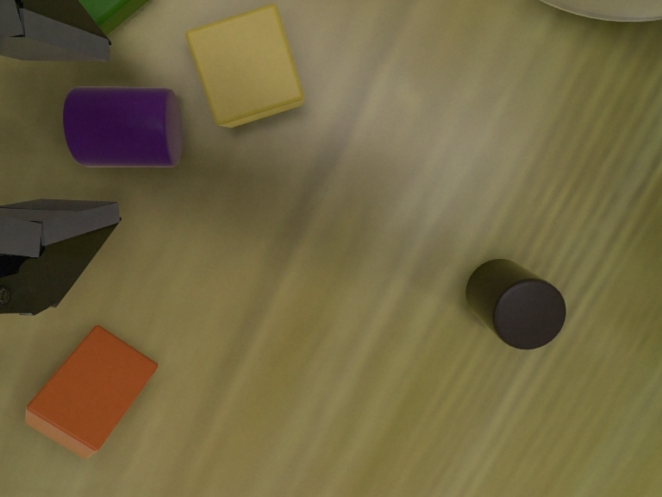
Which is further off, the dark round block at (496,283) or the yellow cube block at (244,62)?
(A) the dark round block (B) the yellow cube block
Answer: A
need width of the purple round block at (153,123)
(A) 0.057 m (B) 0.006 m (C) 0.027 m (D) 0.013 m
Answer: C
Check whether the width of the orange block at (61,405) is under 0.02 m.
(A) No (B) Yes
Answer: A
Is the yellow cube block at (244,62) more than 0.02 m wide, edge to edge?
(A) Yes (B) No
Answer: A
How wide is the dark round block at (496,283) where the fingers would close on it?
(A) 0.027 m (B) 0.056 m
Answer: A
What is the maximum extent of the dark round block at (496,283)?
(A) 0.041 m (B) 0.019 m
Answer: A
